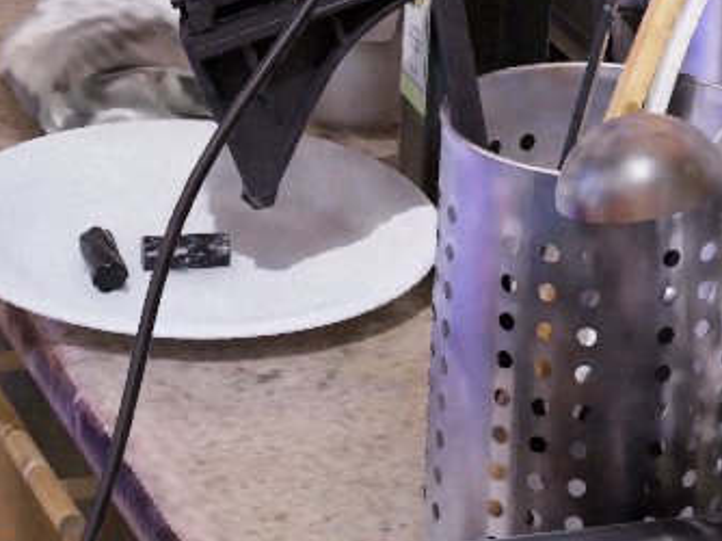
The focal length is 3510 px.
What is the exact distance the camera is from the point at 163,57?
1.746m

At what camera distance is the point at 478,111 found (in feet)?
4.035

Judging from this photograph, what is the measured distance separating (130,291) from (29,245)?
6.3 cm

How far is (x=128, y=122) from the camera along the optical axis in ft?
5.377

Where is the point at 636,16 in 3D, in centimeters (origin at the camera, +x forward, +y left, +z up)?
(168.7, -13.3, 12.3)

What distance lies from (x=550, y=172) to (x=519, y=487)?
11.9 centimetres

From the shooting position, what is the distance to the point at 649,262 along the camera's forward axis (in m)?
1.184

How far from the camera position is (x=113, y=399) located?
1424 mm

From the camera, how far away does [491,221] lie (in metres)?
1.195

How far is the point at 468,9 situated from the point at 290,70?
141 mm

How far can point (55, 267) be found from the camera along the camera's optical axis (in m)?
1.537

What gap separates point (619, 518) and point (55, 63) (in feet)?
1.920

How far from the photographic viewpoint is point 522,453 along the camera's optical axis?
3.990ft

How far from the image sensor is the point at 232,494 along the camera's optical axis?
134.7cm

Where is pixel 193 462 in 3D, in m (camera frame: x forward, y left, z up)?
(1.373, 0.065, -0.075)

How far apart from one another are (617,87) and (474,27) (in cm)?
32.7

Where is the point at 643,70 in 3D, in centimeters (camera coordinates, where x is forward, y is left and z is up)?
(125.2, -10.1, 7.2)
